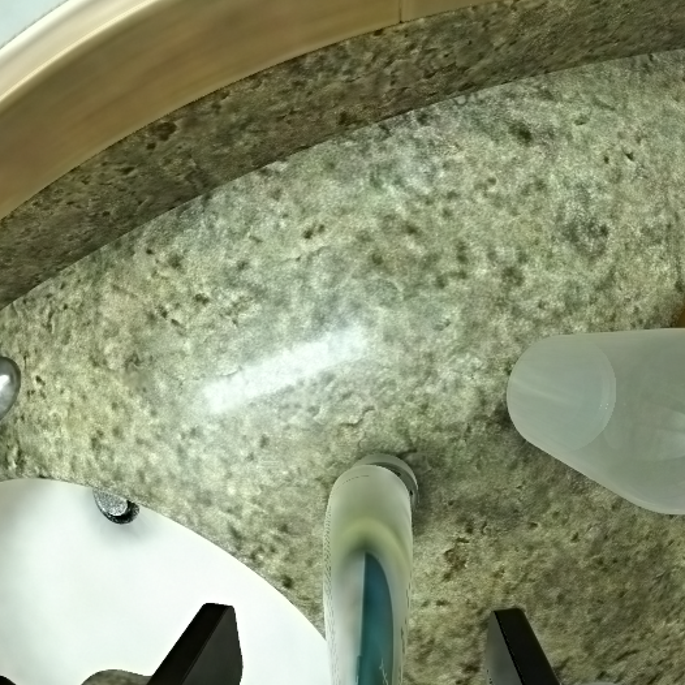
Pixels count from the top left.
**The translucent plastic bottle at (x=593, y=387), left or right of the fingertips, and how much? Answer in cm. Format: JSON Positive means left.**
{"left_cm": -7.1}

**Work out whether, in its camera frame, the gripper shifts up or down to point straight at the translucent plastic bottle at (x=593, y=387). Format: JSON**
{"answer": "up"}

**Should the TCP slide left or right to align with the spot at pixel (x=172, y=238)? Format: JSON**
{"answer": "left"}

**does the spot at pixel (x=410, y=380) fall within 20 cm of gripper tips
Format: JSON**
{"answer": true}

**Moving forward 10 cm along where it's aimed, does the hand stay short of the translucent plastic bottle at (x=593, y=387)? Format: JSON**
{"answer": false}

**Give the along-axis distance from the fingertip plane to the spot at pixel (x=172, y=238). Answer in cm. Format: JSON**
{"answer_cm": 13.8}

